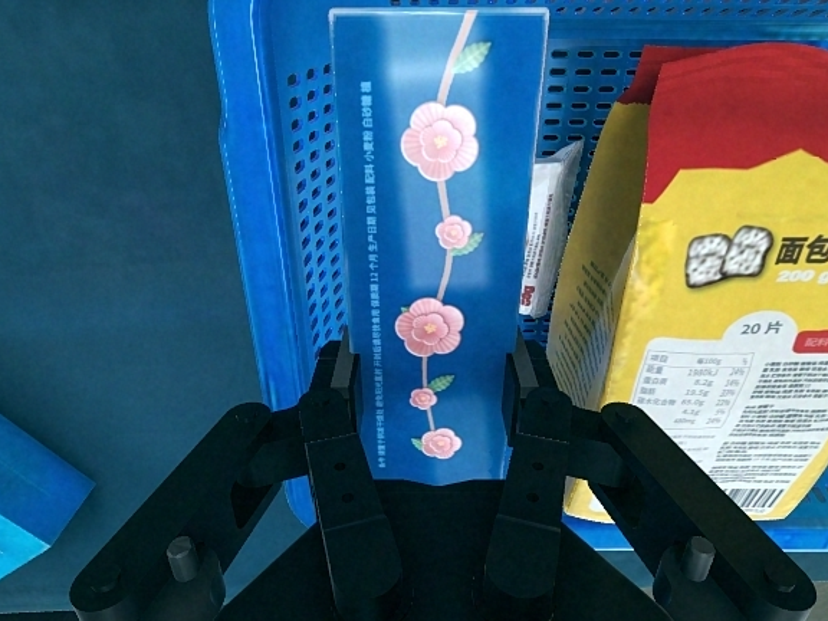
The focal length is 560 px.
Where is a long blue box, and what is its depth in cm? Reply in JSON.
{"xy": [443, 99], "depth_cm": 13.3}
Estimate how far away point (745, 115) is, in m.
0.164
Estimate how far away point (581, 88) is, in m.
0.268
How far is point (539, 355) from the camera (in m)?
0.175
